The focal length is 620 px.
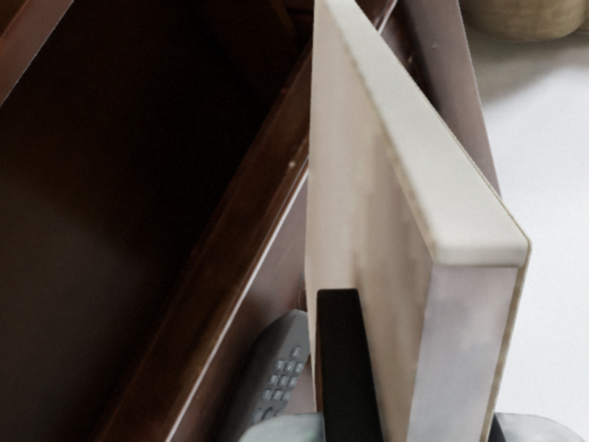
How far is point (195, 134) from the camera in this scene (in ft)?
1.563

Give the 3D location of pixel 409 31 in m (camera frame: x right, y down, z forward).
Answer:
(0.082, -0.134, 0.440)

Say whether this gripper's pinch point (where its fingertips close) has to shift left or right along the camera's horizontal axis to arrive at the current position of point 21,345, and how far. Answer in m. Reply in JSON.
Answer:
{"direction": "left", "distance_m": 0.189}

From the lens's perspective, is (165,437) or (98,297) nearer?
(165,437)

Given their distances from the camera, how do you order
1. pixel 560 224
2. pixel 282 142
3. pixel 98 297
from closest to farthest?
pixel 282 142
pixel 98 297
pixel 560 224

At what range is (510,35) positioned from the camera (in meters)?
0.807

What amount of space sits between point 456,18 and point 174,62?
8.02 inches

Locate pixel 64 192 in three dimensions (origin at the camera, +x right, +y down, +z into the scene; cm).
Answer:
(-14.6, -1.8, 39.1)

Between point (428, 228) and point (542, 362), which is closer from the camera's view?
point (428, 228)

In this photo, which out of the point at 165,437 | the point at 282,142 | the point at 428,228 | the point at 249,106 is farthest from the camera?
the point at 249,106

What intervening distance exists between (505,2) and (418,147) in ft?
2.422

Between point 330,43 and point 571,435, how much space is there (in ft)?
0.357

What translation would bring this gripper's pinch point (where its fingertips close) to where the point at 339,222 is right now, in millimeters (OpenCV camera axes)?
(-5, -20, 24)

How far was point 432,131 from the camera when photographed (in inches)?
3.16

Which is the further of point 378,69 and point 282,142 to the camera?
point 282,142

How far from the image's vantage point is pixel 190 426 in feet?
1.172

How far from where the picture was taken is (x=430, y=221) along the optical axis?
59 mm

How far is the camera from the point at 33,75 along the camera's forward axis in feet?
1.156

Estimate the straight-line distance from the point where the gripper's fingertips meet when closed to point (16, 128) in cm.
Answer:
30.6

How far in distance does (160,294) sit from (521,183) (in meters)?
0.498

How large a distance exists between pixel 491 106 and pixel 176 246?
0.539 metres

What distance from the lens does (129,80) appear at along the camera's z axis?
41.0 cm

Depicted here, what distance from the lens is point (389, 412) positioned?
0.076 metres

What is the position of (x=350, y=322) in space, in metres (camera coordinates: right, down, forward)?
(0.009, 0.016, 0.097)

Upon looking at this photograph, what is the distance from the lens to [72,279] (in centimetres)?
41.4

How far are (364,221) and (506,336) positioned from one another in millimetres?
40

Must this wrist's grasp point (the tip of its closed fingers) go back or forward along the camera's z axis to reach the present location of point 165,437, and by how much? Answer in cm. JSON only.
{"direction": "forward", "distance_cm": 17.7}
